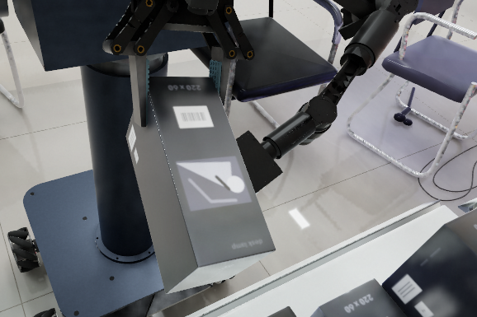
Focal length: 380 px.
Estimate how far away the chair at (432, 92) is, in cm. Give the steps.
Actual size ≈ 64.6 cm
Edge pixels: (391, 162), (470, 30)
Size in the image = √((470 − 391)² + (162 − 30)²) = 154 px
Distance = focal length × actual size ÷ size in the image = 380 × 64.6 ÷ 154 = 159.4 cm
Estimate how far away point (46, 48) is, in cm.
51.0
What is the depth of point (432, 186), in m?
1.83
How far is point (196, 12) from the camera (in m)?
0.31
